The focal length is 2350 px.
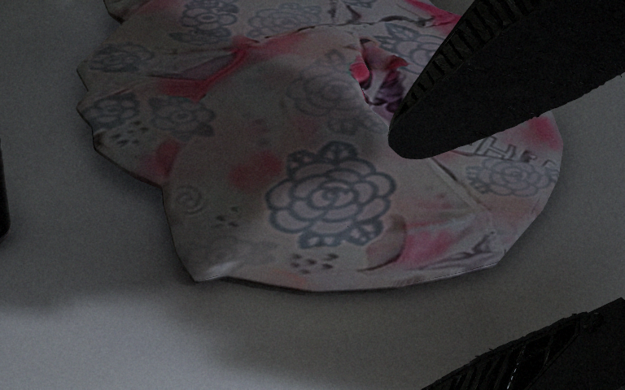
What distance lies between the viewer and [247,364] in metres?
0.88

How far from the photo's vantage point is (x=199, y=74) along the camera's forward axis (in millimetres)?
1009

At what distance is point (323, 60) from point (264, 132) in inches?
2.20

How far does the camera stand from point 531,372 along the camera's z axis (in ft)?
1.51

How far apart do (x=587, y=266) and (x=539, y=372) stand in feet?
1.56

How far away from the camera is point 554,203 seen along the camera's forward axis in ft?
3.14

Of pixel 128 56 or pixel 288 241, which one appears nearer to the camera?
pixel 288 241

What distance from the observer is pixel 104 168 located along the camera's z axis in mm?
983

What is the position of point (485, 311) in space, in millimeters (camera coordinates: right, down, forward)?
(66, 45, 904)

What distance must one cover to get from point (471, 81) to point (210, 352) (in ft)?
1.17

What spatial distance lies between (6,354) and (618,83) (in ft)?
0.99

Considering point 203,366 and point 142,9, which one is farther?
point 142,9

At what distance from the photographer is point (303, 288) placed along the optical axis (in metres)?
0.91

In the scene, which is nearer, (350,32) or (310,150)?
(310,150)

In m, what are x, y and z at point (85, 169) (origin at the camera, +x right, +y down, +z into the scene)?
(-0.095, -0.011, 0.983)

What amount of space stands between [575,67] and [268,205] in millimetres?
409

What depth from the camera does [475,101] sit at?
553 mm

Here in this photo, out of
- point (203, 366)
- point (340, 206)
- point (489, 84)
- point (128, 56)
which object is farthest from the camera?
point (128, 56)

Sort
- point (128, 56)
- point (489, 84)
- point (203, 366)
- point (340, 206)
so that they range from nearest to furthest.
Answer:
point (489, 84) < point (203, 366) < point (340, 206) < point (128, 56)

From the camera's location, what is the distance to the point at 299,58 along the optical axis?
1.02 metres

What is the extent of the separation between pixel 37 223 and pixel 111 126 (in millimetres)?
56

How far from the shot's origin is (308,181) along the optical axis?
0.95m

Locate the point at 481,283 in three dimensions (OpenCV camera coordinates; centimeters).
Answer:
(6.6, 3.5, 91.7)
